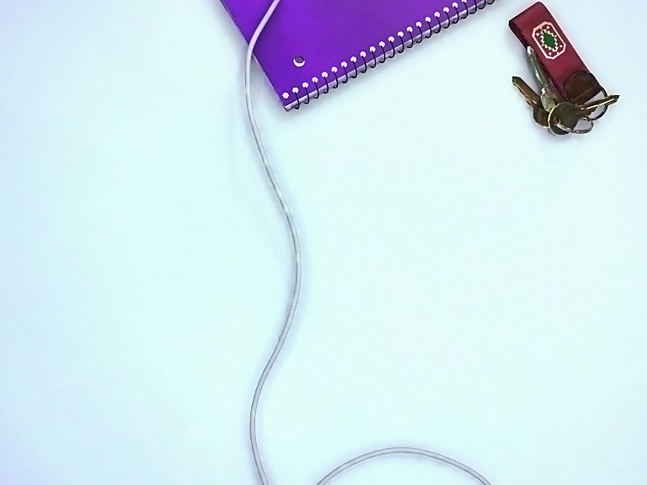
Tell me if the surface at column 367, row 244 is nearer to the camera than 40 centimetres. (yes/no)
No.

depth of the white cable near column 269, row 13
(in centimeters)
54.5

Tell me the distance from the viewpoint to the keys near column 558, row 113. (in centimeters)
56.4

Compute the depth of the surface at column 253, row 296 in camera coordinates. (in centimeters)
54.2

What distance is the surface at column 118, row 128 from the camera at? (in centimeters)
54.3

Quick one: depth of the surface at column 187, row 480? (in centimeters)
52.6

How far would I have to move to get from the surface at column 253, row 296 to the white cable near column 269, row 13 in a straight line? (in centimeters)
19.9

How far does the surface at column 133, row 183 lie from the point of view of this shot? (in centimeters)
54.0

